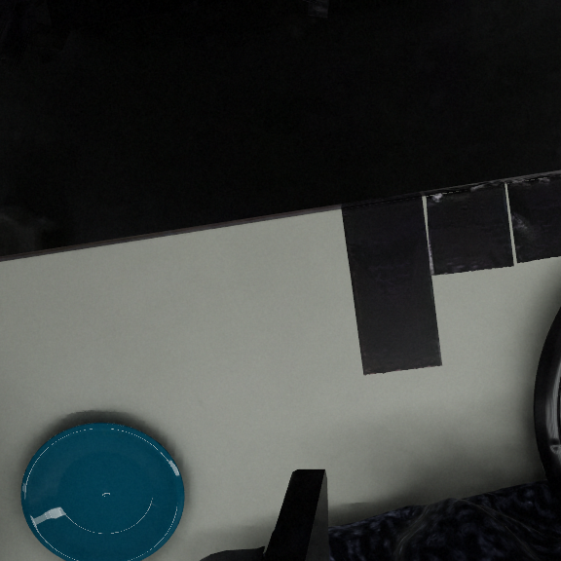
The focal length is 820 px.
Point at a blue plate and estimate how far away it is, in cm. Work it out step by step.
Location: (125, 484)
Edge pixels: (20, 491), (185, 491)
Span in the image = 185 - 20 = 165 px
Real span ~ 10.0 cm
Depth = focal length * real span / span in the image = 820 * 10.0 / 165 = 49.7 cm
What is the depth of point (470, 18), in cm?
121.5
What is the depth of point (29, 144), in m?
1.229
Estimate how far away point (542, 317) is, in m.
0.514
